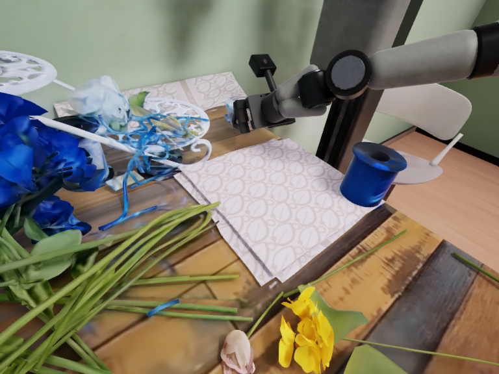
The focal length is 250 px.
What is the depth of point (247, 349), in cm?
24.7
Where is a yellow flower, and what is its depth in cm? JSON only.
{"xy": [311, 348], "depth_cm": 24.0}
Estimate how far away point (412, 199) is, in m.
1.610
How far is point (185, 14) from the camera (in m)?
0.610
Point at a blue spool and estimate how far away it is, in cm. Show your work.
Location: (378, 178)
Edge pixels: (363, 206), (383, 145)
Size in pixels = √((383 − 363)² + (206 − 145)²) = 64 px
Real size ≈ 11.4 cm
Distance from the camera = focal length × real size ÷ size in pixels = 250 × 11.4 ÷ 64 = 44.5 cm
